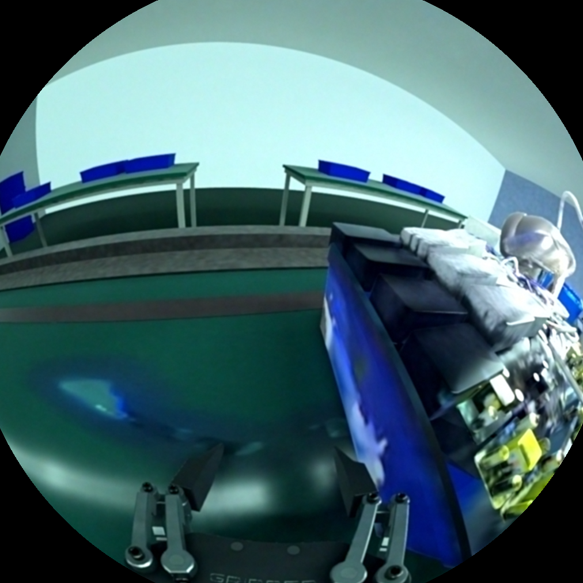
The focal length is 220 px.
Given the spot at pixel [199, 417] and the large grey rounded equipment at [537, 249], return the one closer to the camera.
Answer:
spot at pixel [199, 417]
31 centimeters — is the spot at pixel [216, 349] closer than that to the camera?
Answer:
Yep.
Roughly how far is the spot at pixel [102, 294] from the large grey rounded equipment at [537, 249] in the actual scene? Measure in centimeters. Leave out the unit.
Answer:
89.8
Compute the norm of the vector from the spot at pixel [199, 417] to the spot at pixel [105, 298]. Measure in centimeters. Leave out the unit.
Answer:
23.7
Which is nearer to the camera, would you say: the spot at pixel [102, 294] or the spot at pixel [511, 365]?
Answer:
spot at pixel [511, 365]
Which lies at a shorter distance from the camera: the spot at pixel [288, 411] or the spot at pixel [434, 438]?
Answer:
spot at pixel [434, 438]
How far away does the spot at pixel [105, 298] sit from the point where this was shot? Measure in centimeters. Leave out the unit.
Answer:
24.7
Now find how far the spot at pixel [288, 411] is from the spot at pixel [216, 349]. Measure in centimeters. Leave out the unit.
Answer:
10.0
